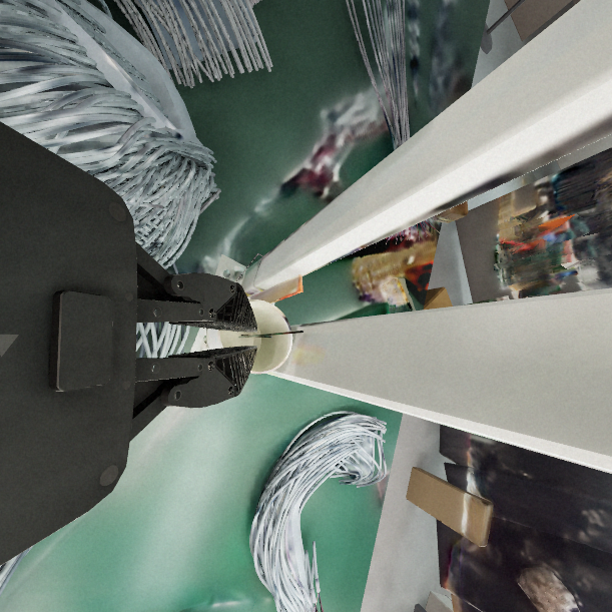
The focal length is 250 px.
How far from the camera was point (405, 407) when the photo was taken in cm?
12.8

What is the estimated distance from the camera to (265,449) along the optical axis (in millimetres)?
576

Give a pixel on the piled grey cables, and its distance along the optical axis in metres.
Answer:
[46, 93], 0.324 metres

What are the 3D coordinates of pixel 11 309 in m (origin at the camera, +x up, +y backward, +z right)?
(-0.001, -0.053, -0.052)

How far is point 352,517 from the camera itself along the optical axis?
2.143 feet

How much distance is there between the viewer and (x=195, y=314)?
123 mm

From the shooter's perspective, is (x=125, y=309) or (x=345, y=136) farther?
(x=345, y=136)

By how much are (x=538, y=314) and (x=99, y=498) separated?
152 millimetres

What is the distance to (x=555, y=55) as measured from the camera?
0.12 m

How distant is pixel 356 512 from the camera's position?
2.168ft

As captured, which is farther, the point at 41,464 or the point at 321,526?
the point at 321,526

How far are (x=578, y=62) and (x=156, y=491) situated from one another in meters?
0.70

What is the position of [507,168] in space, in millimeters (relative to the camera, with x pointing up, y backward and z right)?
(75, -136, 115)

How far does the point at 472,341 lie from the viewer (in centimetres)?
11.0

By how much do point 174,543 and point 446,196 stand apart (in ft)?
2.31

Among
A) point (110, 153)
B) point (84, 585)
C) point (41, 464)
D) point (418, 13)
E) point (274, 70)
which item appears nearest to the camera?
point (41, 464)

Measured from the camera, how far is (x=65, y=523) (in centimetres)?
5.6

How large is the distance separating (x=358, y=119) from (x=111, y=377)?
3.244ft
